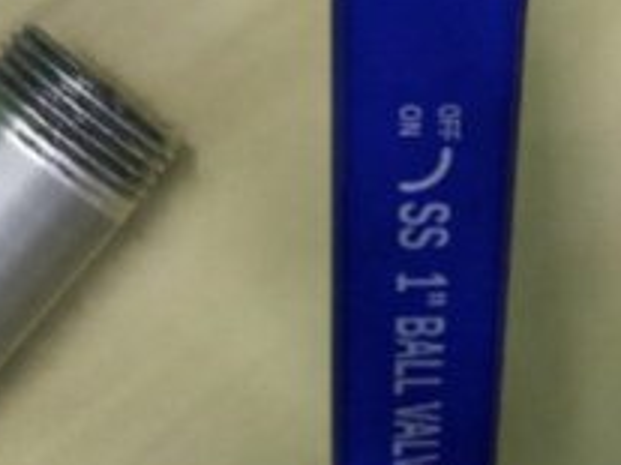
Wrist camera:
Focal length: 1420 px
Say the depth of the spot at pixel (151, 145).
It's roughly 0.209 m from the lens.

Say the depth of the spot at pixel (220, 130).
It's roughly 0.232 m from the lens.

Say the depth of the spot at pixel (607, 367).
It's roughly 0.225 m from the lens.

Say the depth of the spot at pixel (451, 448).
It's roughly 0.150 m from the lens.

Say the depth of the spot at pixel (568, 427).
It's roughly 0.225 m from the lens.

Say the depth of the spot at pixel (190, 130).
It's roughly 0.233 m from the lens.

